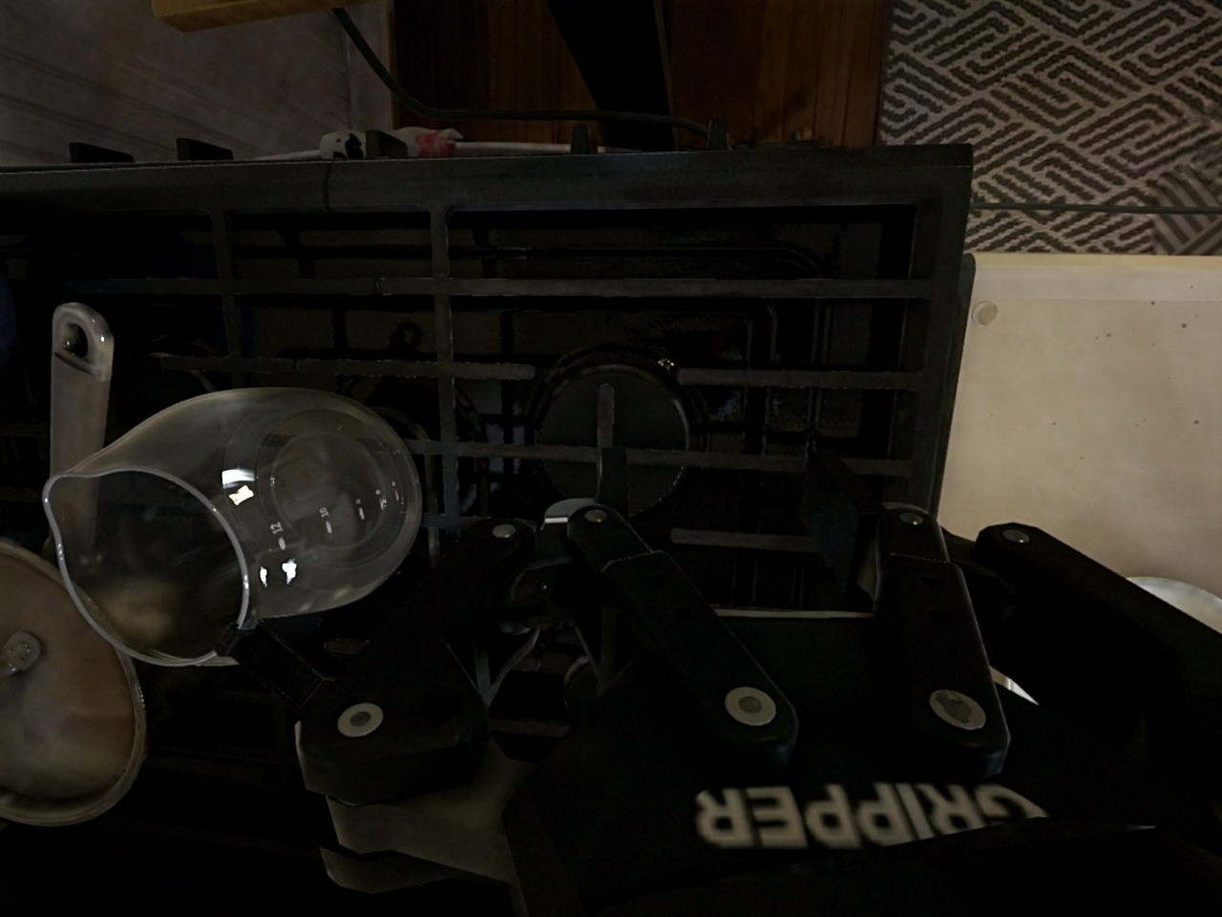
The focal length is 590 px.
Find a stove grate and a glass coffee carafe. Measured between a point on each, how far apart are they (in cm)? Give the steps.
Stove grate: at (151, 195), depth ≈ 38.2 cm
Glass coffee carafe: at (322, 493), depth ≈ 29.6 cm
Gap across the image ≈ 24.0 cm
Depth gap = 38.2 − 29.6 = 8.6 cm
Total distance = √(gap across the image² + depth gap²) = √(24.0² + 8.6²) = 25.5 cm
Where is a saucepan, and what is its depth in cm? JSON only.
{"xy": [68, 421], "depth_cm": 30.2}
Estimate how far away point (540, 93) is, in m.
1.207
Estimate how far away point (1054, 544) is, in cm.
11.5
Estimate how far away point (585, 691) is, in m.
0.452
